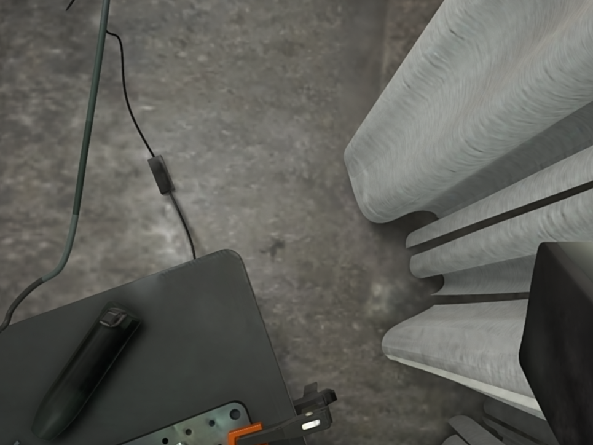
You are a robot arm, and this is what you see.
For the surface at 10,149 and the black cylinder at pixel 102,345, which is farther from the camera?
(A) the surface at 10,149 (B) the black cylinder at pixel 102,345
(A)
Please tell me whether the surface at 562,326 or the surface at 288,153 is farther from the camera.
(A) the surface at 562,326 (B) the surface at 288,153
(B)
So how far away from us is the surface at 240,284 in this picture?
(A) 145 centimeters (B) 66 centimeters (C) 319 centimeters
(B)
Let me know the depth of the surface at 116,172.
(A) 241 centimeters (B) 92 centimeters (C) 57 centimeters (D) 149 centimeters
(D)
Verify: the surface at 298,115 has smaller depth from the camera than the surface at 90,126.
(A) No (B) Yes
(A)
